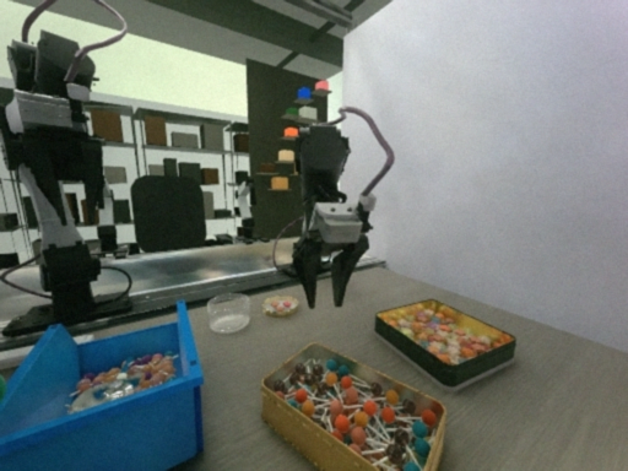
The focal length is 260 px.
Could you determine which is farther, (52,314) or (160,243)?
(160,243)

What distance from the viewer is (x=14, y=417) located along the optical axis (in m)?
0.218

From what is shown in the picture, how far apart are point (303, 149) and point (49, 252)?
54.1cm

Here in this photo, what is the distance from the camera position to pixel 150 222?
177.5 centimetres

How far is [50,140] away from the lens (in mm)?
335

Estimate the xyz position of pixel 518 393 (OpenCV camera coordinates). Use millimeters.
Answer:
(293, 226, 367)

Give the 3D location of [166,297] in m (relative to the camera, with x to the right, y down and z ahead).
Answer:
(-0.382, 0.160, 0.663)

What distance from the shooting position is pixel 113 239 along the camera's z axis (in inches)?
42.70

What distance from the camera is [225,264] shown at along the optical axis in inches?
36.81

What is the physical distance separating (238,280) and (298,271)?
0.431 m

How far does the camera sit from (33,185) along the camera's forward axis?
1.702 feet

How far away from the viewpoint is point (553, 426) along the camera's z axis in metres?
0.316

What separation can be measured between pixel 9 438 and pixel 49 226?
480 mm

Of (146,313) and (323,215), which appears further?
(146,313)

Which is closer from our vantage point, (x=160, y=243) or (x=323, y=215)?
(x=323, y=215)

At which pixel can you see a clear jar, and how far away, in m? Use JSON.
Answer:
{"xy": [226, 307], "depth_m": 0.575}

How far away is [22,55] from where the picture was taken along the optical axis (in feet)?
1.219

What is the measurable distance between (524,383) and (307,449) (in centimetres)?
34.3
